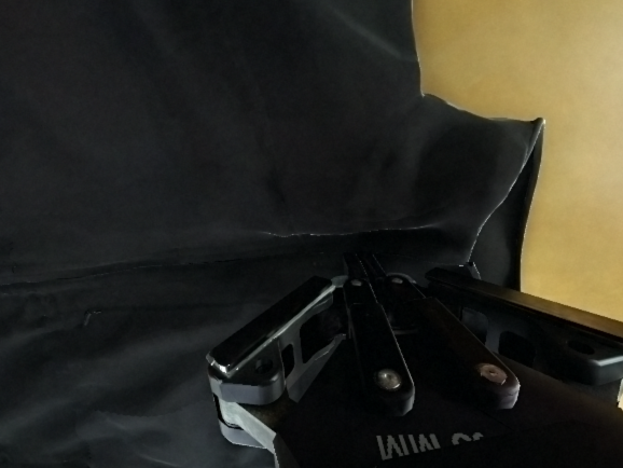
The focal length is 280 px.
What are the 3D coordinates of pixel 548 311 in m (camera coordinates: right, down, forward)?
(0.077, 0.025, 0.095)

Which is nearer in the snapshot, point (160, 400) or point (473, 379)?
point (473, 379)

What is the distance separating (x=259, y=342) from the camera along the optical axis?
0.282 ft

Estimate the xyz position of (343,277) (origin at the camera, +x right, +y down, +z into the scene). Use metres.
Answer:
(0.016, 0.022, 0.142)

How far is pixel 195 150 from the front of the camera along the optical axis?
154mm

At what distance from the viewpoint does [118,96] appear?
0.147 meters

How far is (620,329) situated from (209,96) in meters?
0.183

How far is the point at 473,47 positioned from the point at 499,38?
0.047 ft

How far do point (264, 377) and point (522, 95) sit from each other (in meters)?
0.204

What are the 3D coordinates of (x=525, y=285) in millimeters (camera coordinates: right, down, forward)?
(157, 38, 212)

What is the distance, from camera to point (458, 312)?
0.391 ft

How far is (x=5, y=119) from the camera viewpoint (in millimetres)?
143

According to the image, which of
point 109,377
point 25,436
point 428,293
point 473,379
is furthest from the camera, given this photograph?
point 25,436

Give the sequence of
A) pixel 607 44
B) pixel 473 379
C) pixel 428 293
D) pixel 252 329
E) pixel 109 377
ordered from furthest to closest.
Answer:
pixel 109 377, pixel 607 44, pixel 428 293, pixel 252 329, pixel 473 379

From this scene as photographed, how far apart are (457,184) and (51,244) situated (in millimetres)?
234

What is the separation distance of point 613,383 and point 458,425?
54 mm

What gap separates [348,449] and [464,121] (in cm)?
13.4

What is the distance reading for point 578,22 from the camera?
15.6 centimetres

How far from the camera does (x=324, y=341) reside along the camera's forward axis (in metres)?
0.123

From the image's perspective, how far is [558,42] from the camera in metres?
0.159

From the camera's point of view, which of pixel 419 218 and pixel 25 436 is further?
pixel 25 436

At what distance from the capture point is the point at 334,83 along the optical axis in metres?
0.124

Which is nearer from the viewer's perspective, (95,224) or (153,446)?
(95,224)
